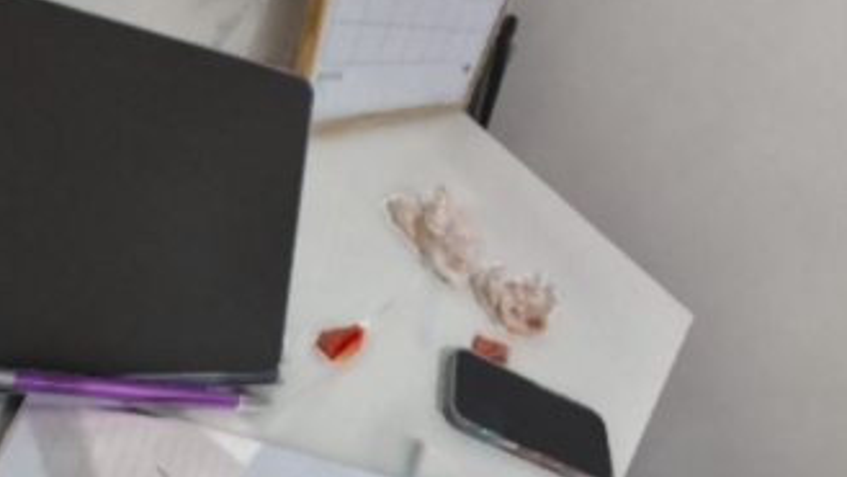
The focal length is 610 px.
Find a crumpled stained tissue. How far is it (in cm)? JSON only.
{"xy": [516, 308], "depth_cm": 54.6}
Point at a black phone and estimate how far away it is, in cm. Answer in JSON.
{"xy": [482, 406], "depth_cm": 44.6}
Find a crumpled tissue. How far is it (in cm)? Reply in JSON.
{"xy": [438, 228], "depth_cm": 57.2}
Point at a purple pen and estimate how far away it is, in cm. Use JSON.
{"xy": [6, 377], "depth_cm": 26.5}
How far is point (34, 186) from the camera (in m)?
0.271
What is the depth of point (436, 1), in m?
0.645
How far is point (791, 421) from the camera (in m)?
0.968
